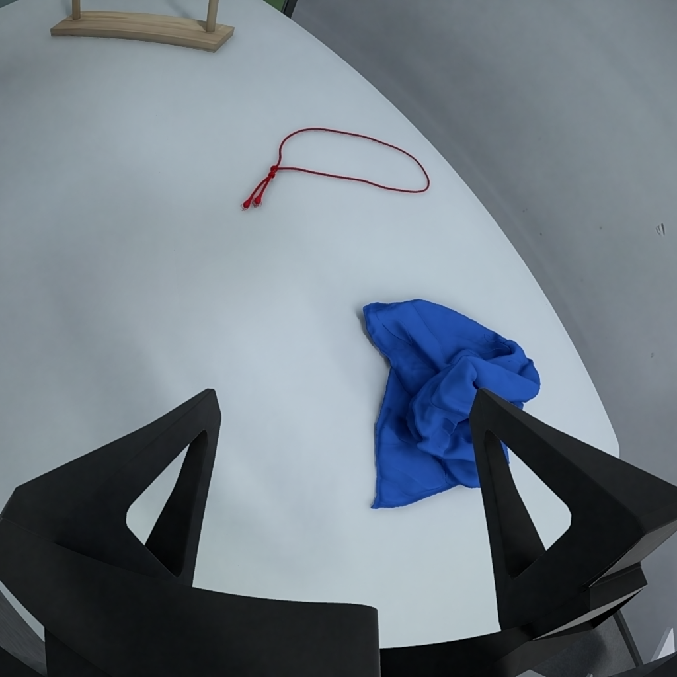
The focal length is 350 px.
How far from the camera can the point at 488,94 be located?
642 mm

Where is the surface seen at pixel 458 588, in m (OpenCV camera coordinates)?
(0.134, 0.278, 0.301)

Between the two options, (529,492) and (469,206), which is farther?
(469,206)

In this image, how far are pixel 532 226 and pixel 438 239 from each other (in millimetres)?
563

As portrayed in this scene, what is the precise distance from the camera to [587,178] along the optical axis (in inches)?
23.52

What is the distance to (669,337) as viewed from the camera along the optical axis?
0.61 metres

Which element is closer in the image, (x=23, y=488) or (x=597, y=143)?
(x=23, y=488)

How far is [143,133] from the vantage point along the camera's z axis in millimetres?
307

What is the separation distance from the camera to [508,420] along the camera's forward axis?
0.09 meters

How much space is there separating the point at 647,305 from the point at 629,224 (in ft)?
0.72

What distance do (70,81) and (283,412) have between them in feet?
1.75

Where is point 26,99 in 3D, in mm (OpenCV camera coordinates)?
(-426, -327, 252)

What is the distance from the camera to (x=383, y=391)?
0.33 m

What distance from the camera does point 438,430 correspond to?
0.929ft

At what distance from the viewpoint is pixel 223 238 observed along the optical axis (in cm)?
31.1

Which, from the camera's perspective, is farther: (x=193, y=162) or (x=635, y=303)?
(x=635, y=303)

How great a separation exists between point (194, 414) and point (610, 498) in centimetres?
10.5
